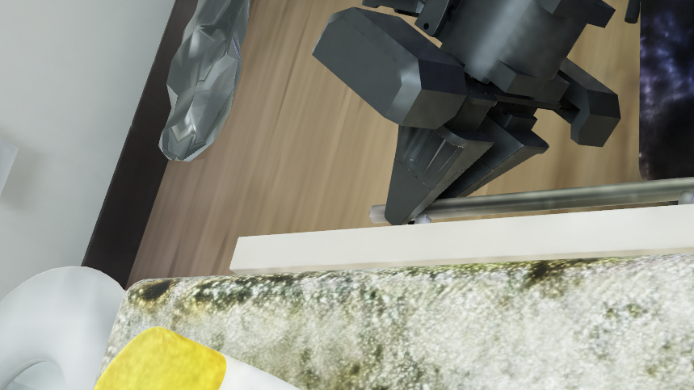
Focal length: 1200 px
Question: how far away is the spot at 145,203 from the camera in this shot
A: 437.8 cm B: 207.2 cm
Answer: B

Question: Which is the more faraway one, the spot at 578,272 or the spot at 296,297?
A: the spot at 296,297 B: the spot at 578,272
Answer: A

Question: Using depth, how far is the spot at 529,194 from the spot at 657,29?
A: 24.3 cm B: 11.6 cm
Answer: B

